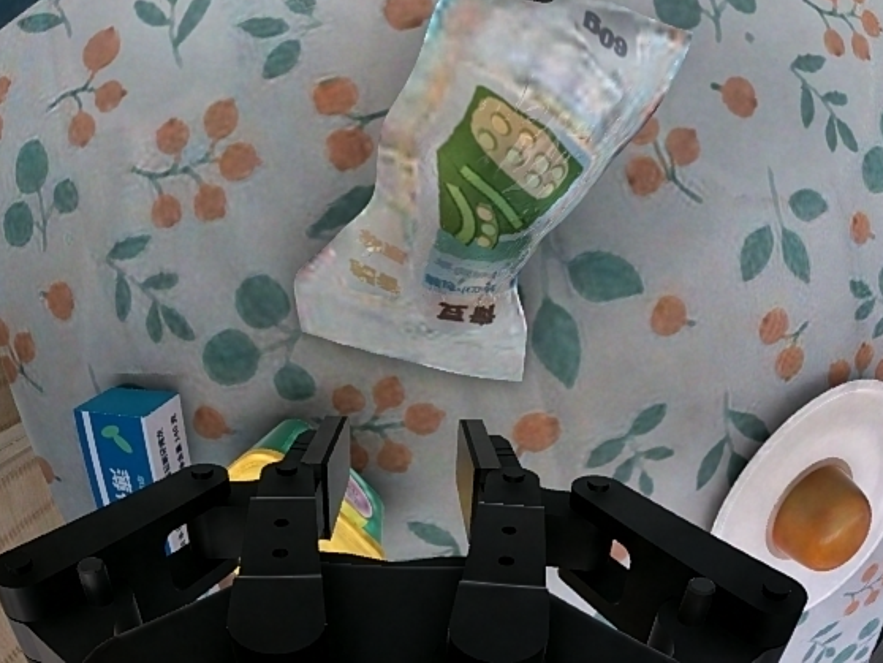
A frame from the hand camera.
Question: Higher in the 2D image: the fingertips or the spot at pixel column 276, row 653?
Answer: the fingertips

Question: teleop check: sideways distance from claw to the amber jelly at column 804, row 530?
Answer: right 25.6 centimetres

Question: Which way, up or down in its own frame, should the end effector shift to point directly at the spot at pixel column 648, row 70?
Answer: up

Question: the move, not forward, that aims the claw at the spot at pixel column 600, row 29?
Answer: right 6.9 centimetres, then up 13.9 centimetres

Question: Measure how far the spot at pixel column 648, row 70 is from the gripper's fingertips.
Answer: about 15.8 centimetres

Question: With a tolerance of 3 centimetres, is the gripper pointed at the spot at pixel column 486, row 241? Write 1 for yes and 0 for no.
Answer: 0

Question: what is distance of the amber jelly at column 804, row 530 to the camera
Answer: about 24.3 centimetres

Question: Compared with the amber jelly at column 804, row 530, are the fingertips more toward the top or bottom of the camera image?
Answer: top

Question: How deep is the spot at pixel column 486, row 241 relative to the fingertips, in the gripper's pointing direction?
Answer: about 5.2 centimetres

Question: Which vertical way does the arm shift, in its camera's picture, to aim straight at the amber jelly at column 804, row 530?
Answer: down

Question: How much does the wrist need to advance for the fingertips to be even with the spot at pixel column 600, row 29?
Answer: about 2.5 centimetres

